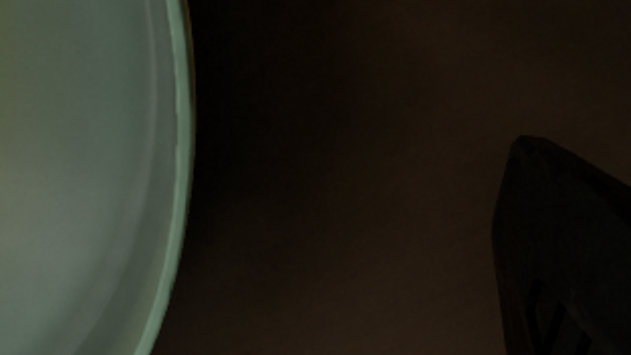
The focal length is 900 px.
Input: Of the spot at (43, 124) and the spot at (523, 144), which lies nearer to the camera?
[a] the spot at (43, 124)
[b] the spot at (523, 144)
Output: b
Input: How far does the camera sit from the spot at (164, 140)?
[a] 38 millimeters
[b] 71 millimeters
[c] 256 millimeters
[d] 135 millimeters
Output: d
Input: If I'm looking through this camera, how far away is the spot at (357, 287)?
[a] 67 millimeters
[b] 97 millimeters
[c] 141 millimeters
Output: c
